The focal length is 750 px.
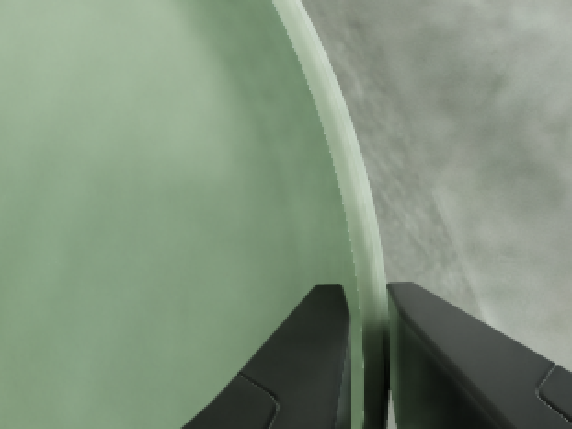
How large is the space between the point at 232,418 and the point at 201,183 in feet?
0.26

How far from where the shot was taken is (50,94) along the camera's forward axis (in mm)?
164

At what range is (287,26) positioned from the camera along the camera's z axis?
0.10 meters

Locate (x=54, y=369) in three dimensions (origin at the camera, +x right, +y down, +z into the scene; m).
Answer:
(-0.055, 0.037, 0.176)

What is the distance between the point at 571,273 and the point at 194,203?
0.34m

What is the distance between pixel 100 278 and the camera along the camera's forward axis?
6.36 inches

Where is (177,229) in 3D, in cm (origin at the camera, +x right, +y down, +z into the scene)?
(-2.1, 0.3, 14.5)

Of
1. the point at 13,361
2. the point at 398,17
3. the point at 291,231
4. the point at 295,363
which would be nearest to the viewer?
the point at 295,363

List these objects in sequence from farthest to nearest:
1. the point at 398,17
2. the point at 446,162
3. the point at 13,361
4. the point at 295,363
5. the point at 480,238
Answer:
1. the point at 398,17
2. the point at 446,162
3. the point at 480,238
4. the point at 13,361
5. the point at 295,363

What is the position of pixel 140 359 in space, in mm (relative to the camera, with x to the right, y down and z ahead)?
(-31, 31, 157)

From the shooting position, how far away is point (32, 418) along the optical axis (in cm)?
18.5

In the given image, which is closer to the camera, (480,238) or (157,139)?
(157,139)

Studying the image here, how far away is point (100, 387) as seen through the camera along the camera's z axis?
0.547 feet

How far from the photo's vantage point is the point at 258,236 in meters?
0.13

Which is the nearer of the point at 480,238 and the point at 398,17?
the point at 480,238

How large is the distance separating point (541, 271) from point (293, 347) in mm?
365

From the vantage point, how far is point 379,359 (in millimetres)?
94

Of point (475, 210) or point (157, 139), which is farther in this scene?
point (475, 210)

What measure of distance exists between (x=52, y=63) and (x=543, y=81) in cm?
42.8

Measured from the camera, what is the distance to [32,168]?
0.562 ft

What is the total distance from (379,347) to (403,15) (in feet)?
1.50

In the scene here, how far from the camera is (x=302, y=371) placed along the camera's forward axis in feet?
0.25

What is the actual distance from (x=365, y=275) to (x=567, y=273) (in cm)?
36.2
